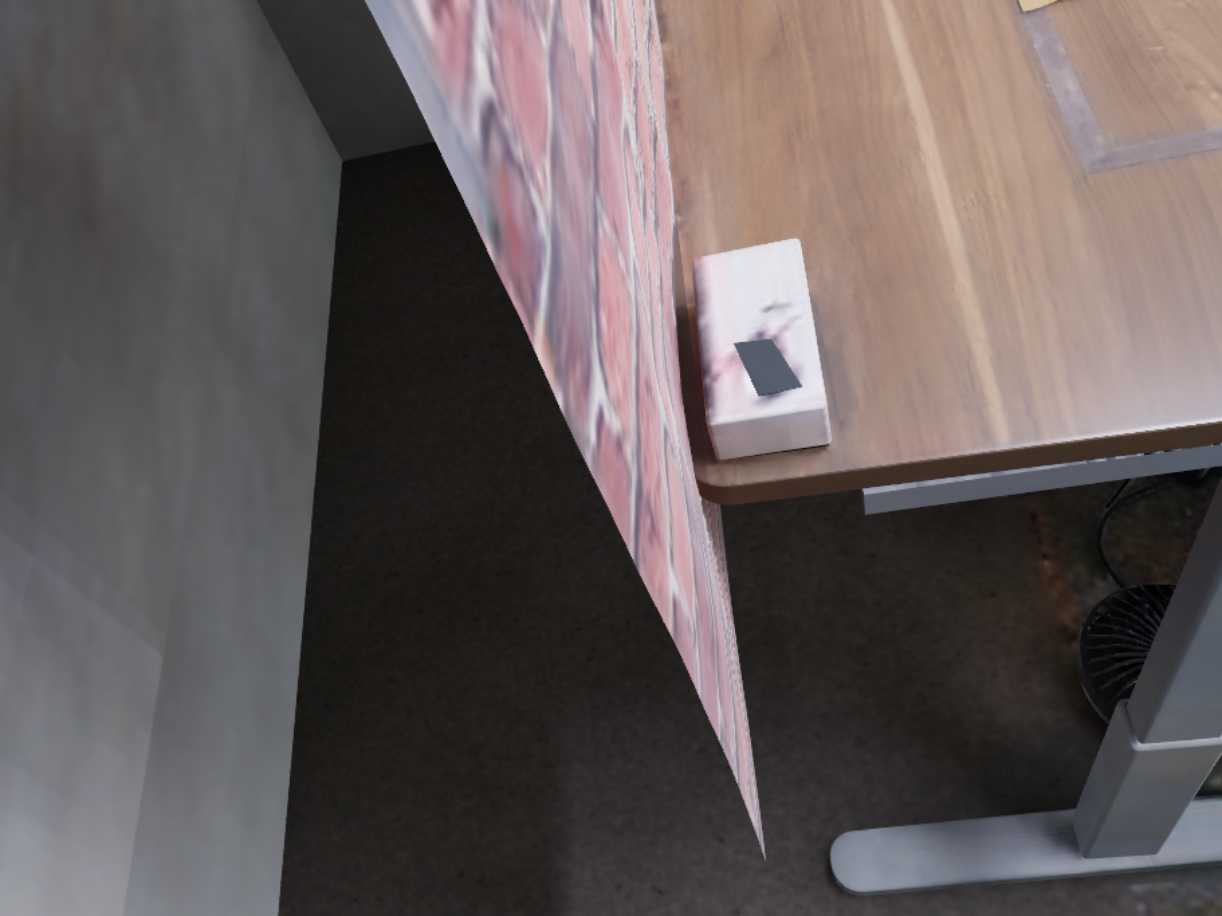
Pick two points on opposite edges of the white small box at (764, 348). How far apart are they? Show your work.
Actual span ≈ 7.2 cm
Edges: (700, 358), (816, 341)
Apparent span = √((816 - 700)² + (358 - 341)²) = 117 px
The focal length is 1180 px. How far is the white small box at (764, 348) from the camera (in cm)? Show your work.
Depth = focal length × actual span / apparent span = 1180 × 7.2 / 117 = 72.6 cm
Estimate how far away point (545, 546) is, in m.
1.789
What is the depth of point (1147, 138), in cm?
79.5
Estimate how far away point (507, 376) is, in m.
1.991
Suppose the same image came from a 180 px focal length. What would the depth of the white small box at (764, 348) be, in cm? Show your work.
Depth = focal length × actual span / apparent span = 180 × 7.2 / 117 = 11.1 cm
